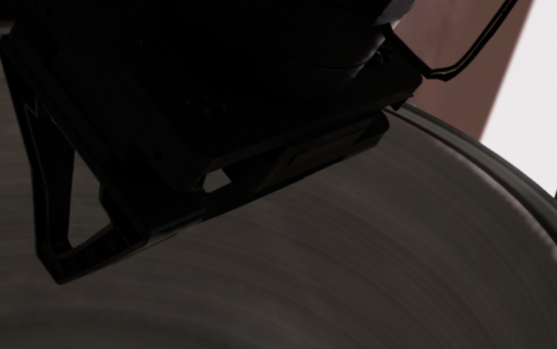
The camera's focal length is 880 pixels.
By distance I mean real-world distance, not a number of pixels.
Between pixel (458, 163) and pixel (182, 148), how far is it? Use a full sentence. The distance separating pixel (182, 148) and pixel (458, 163) is roughly 0.248 m.
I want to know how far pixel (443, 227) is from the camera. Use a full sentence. Pixel (443, 227) is at a depth of 0.439 m.
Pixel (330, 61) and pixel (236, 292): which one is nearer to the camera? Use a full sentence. Comparing pixel (330, 61) and pixel (236, 292), the smaller distance from the camera belongs to pixel (330, 61).
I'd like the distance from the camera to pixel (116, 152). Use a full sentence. The depth of pixel (116, 152) is 0.215 m.
